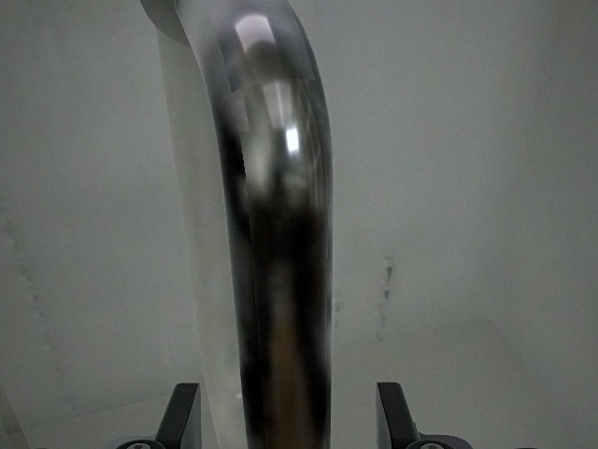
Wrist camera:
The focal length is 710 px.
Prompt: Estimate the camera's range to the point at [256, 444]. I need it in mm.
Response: The camera is separated from the point at [256, 444] by 168 mm.

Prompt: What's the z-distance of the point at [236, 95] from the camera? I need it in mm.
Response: In camera coordinates, the point at [236, 95] has a depth of 120 mm.

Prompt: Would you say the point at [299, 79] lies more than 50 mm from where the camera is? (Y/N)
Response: Y.

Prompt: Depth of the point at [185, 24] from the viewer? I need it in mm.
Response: The distance between the lens and the point at [185, 24] is 139 mm.

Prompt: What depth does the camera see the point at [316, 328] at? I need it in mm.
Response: The depth of the point at [316, 328] is 145 mm.

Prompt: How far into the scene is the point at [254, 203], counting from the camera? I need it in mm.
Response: The image puts the point at [254, 203] at a depth of 125 mm.

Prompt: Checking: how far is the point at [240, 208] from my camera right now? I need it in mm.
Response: The depth of the point at [240, 208] is 127 mm.

